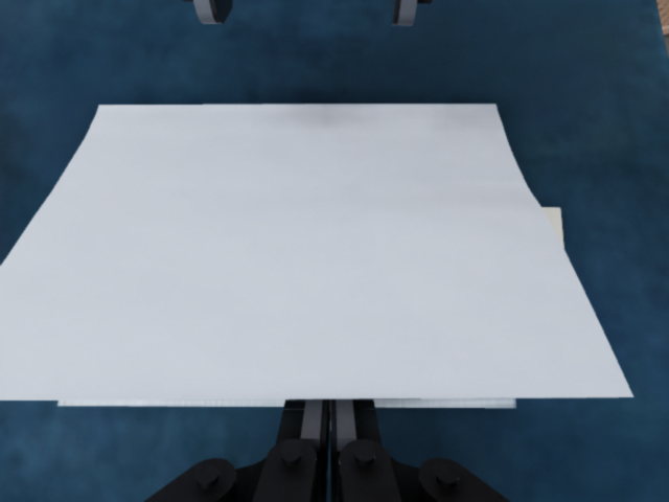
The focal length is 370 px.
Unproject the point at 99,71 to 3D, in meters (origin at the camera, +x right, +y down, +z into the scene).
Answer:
(-0.139, -0.106, 0.219)

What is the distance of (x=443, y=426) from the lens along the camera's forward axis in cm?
17.4

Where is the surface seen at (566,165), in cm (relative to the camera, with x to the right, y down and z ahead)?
(12.8, -4.7, 20.5)

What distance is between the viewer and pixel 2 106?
0.21 m

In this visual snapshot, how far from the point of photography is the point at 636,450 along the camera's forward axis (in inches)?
6.74

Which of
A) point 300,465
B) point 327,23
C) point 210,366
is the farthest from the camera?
point 327,23

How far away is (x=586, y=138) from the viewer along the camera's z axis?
20.9cm

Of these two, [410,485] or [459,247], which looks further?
[459,247]

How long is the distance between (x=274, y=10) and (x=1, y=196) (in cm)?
18.8

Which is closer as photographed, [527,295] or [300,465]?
[300,465]

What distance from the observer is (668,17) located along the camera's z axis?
3.328 ft

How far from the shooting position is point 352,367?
11.3 centimetres

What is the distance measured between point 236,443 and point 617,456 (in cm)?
17.5

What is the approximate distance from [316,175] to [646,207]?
7.05 inches

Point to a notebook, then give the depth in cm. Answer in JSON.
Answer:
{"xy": [395, 309], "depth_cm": 12.5}

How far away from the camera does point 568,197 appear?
0.20 meters

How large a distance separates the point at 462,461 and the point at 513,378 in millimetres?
83

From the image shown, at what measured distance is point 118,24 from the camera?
22.8cm
